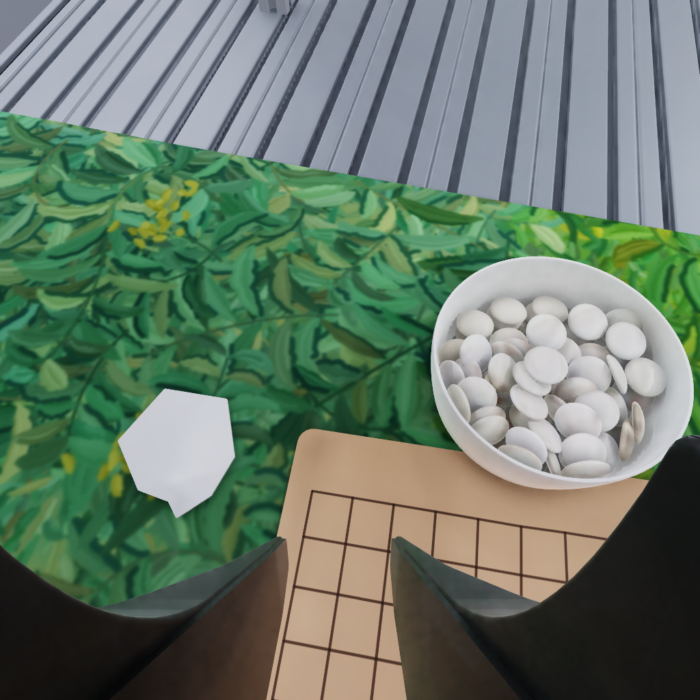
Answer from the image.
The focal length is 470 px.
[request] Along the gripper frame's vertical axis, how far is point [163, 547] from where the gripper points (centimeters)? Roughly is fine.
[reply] Go 10 centimeters down.
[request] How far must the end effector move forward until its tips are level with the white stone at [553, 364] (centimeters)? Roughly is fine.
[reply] Around 12 centimeters to go.
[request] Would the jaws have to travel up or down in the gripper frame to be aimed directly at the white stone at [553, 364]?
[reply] You'd move down.
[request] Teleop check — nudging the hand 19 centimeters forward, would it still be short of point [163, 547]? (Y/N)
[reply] N.
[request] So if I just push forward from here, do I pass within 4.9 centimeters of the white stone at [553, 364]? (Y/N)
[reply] N.
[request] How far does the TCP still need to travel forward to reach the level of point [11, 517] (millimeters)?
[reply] About 97 millimeters along the axis.
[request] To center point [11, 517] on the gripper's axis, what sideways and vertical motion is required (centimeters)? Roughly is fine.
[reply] It's 18 centimeters to the left and 10 centimeters down in the gripper's frame.
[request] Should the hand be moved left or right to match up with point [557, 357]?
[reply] right
